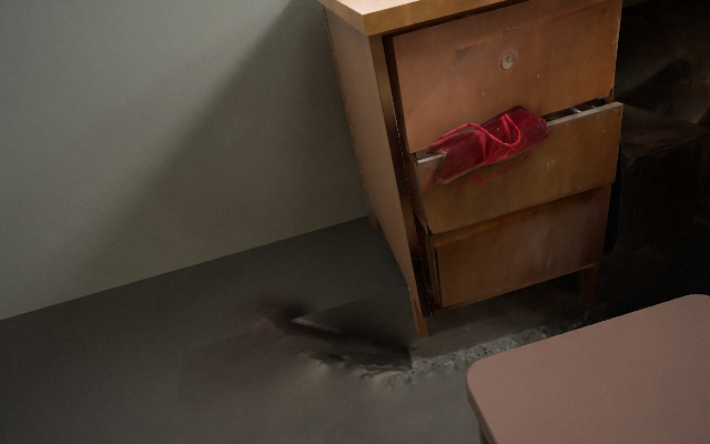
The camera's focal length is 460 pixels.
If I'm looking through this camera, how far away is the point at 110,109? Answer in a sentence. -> The depth is 1.25 m.
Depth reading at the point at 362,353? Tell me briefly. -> About 1.08 m from the camera.
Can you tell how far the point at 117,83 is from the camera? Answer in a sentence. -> I'd say 1.23 m.
